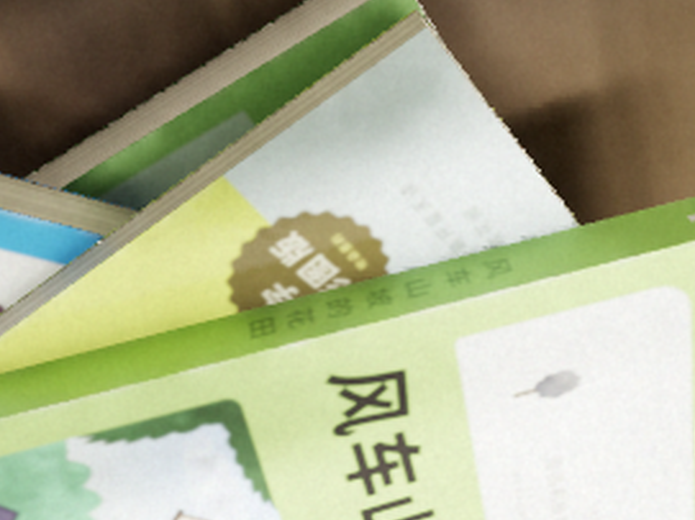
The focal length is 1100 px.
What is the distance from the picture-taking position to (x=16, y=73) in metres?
0.235

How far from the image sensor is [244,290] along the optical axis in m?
0.219

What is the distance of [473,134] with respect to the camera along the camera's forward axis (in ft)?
0.676

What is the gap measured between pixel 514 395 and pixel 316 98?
0.248 feet

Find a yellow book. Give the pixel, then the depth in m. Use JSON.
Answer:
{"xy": [396, 180], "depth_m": 0.209}

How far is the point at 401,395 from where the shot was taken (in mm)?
223

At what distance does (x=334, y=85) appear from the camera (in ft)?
0.651

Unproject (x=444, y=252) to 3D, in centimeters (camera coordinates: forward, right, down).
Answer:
(22.1, 1.9, -0.2)

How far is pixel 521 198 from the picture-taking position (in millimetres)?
217

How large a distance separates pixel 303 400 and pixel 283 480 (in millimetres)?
22

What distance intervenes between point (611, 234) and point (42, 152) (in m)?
0.125

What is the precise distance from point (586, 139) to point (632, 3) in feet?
0.113

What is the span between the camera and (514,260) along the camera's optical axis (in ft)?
0.715

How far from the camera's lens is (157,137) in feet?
0.745

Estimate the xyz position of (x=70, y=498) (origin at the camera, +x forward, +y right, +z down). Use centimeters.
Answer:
(22.5, -5.6, 4.8)
